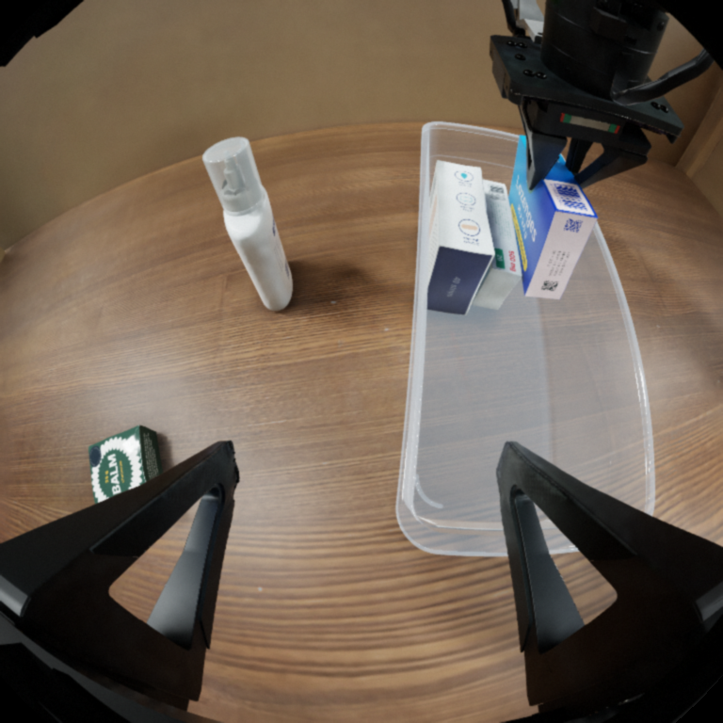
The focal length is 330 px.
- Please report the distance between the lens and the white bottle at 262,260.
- 211 millimeters
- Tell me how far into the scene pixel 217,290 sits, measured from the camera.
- 287 millimeters
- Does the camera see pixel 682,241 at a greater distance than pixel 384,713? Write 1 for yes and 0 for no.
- 1
